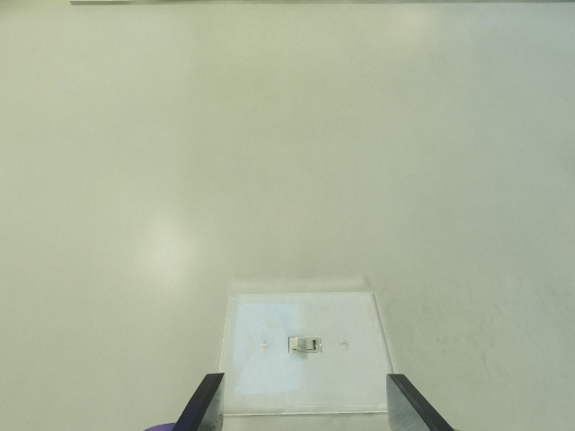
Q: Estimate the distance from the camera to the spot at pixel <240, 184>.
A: approx. 29 cm
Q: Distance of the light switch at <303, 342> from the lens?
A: approx. 17 cm
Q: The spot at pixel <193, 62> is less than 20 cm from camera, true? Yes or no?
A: no
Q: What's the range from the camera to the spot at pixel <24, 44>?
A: approx. 57 cm
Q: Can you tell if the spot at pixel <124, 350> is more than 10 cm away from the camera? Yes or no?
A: yes
